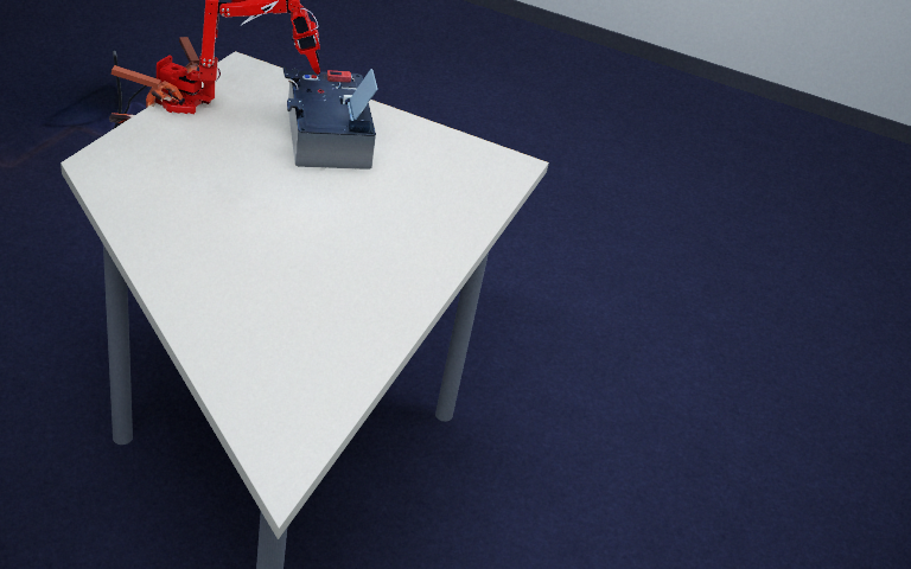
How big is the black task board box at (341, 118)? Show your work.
Physical size: about 17.9 cm
Endpoints: (289, 117), (372, 119)
Size in pixels = sqrt((372 - 289)^2 + (119 - 117)^2) = 83 px
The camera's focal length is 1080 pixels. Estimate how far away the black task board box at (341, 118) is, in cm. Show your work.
Depth = focal length * physical size / size in pixels = 1080 * 17.9 / 83 = 232.9 cm
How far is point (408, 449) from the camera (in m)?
2.594
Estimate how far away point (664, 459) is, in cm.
270.6
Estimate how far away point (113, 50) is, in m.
3.912
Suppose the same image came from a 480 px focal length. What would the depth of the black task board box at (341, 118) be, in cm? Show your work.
Depth = focal length * physical size / size in pixels = 480 * 17.9 / 83 = 103.5 cm
